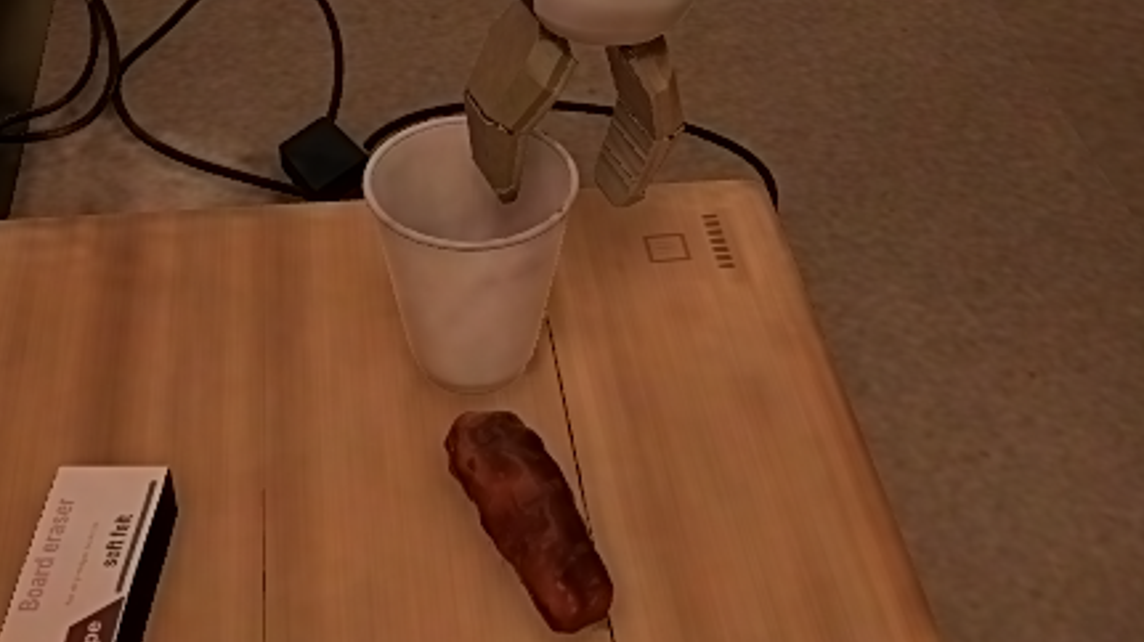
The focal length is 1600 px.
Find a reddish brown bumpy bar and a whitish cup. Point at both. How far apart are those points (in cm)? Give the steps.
Reddish brown bumpy bar: at (505, 476), depth: about 75.1 cm
Whitish cup: at (457, 282), depth: about 76.1 cm
Difference in the image plane: about 9.3 cm
Depth difference = 76.1 - 75.1 = 1.0 cm
Distance = sqrt(difference in the image plane^2 + depth difference^2) = sqrt(9.3^2 + 1.0^2) = 9.4 cm
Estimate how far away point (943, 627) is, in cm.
127.9
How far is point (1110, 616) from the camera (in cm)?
129.3
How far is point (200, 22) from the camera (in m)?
1.94
